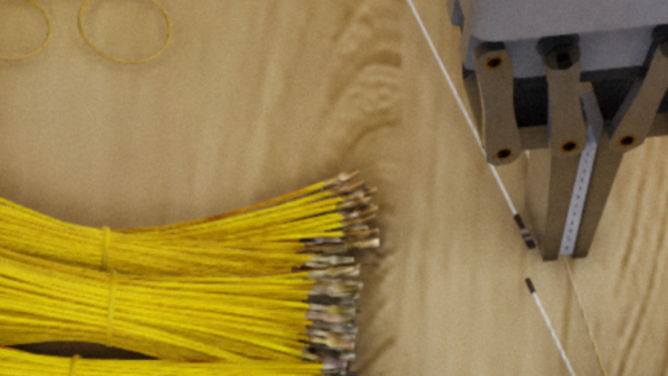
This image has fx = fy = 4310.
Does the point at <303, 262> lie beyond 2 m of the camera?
No
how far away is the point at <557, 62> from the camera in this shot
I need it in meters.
1.24
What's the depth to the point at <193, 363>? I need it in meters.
1.24
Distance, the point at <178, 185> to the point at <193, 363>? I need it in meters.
0.10
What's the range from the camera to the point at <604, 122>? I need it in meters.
1.28
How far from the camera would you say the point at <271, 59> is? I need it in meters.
1.37
